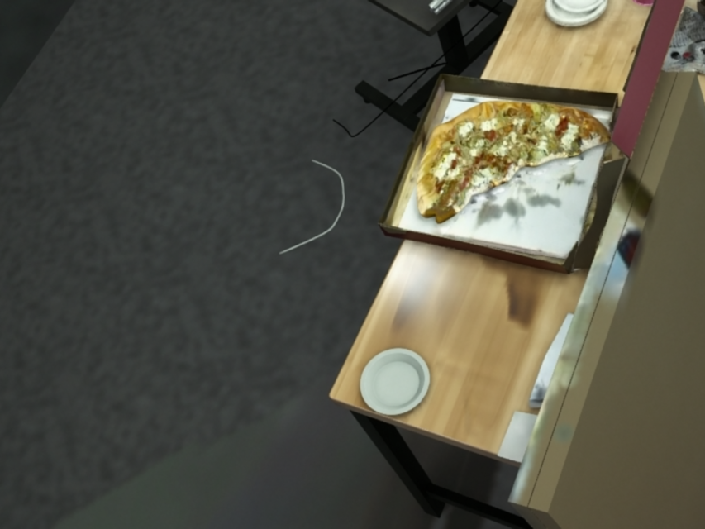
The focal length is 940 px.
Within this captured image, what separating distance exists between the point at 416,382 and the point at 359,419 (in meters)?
0.228

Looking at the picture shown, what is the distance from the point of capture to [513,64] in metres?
2.392

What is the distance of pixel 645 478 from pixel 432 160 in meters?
0.898

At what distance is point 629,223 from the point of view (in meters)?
1.639

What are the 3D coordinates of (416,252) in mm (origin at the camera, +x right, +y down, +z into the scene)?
(150, -28, 2187)

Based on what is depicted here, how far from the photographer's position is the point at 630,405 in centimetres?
166.8

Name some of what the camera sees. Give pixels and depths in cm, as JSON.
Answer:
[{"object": "white plate", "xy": [402, 371], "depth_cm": 204.0}, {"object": "pizza", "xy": [508, 138], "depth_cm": 225.2}]

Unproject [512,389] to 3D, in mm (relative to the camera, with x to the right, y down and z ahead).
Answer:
(332, 259, 1951)

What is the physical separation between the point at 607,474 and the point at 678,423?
1.250 ft

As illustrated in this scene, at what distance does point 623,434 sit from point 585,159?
753 mm

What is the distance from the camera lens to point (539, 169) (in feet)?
7.216

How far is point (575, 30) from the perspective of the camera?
2.390 m

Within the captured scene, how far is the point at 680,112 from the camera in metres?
1.719

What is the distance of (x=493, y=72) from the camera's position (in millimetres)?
2397

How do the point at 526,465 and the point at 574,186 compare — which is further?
the point at 574,186

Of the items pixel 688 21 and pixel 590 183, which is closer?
pixel 590 183

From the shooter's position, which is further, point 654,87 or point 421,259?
point 421,259

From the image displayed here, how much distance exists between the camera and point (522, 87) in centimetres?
229.7
